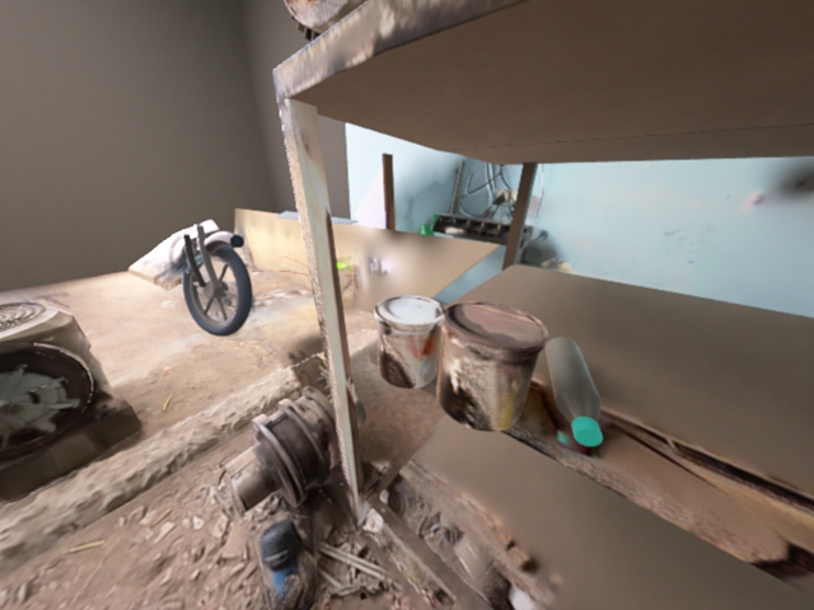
What's the camera's distance to the brown tin seen at (495, 397) in inches? Answer in JSON.
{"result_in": 9.2}

Between the brown tin seen at (495, 397) and the white lidded tin seen at (415, 329), who has larger size in reality? Answer in JSON.
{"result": "brown tin"}

Planning a pinch grasp on the white lidded tin seen at (415, 329): how wide is it in inches? Answer in JSON.
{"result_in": 2.9}

How much jaw opening does the brown tin seen at (495, 397) require in inches? Answer in JSON.
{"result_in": 3.6}

how wide would u say the little bottle seen at (569, 364) is
Use inches. Answer in JSON.
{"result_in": 1.7}

Give the depth of the white lidded tin seen at (415, 329) relative to the camera. Use inches. Answer in JSON.
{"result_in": 10.5}

